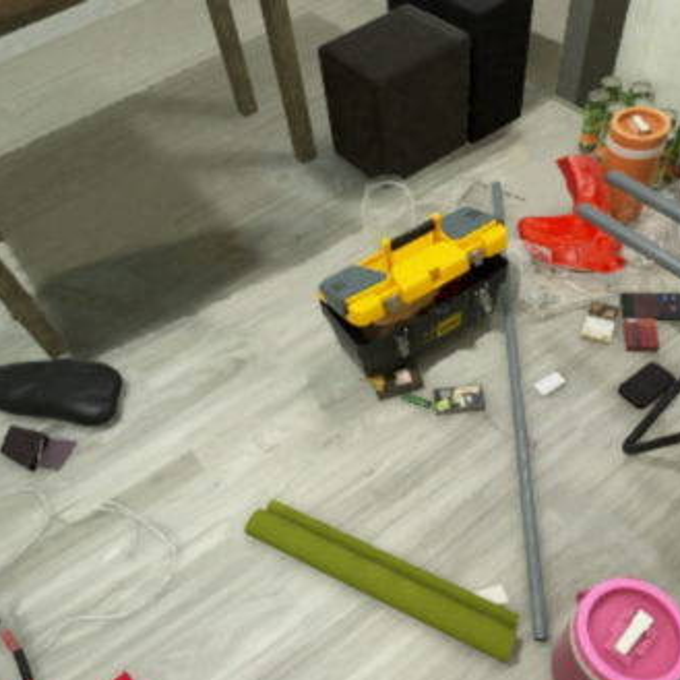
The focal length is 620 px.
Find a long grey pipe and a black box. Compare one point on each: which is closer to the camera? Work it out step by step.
Long grey pipe: pixel (530, 557), depth ~ 103.2 cm
Black box: pixel (406, 100), depth ~ 146.7 cm
Comparison: 103.2 < 146.7
Closer to the camera: long grey pipe
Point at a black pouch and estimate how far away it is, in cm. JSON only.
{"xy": [71, 381], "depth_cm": 131.2}
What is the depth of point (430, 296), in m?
1.232
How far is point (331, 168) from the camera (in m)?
1.717
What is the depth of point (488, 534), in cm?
108.4
